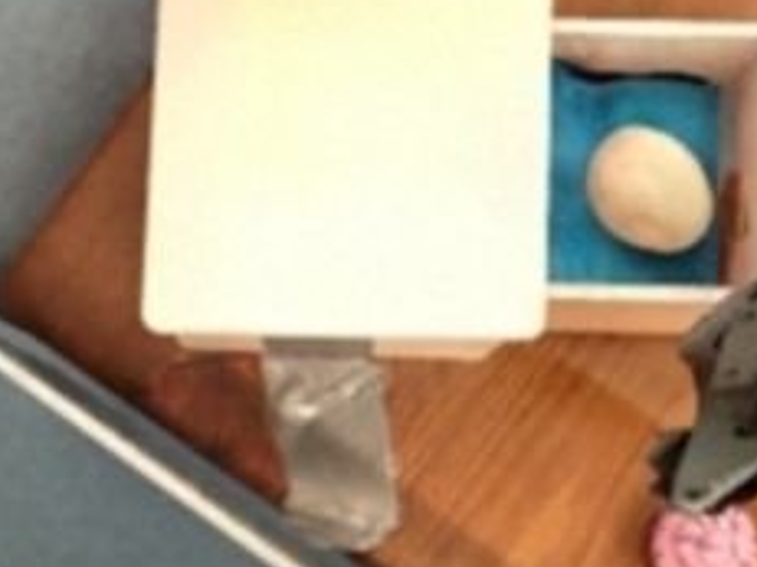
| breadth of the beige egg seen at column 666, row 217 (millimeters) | 56 |
